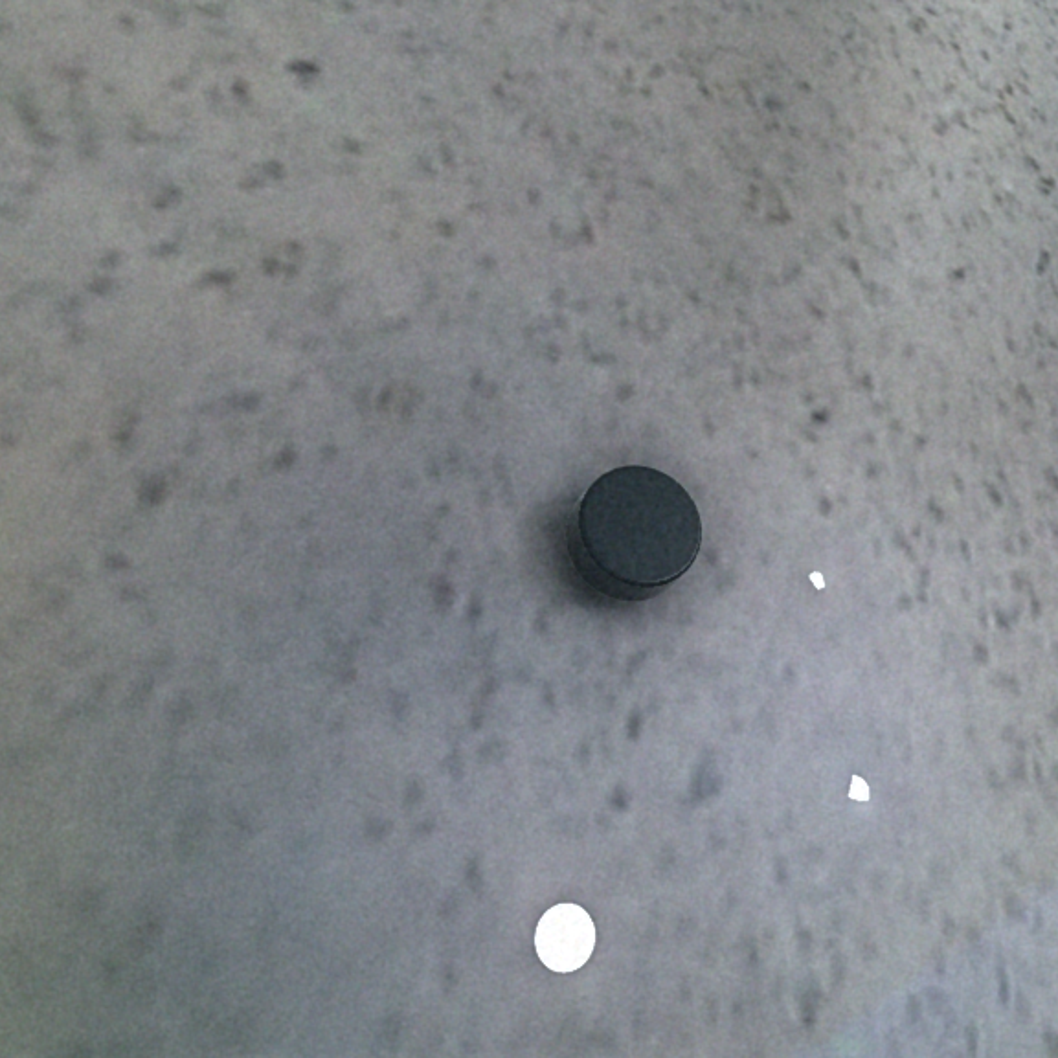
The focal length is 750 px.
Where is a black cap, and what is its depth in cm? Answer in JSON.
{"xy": [636, 509], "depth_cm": 8.1}
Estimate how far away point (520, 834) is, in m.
0.076
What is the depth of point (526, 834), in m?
0.076
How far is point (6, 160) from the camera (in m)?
0.086
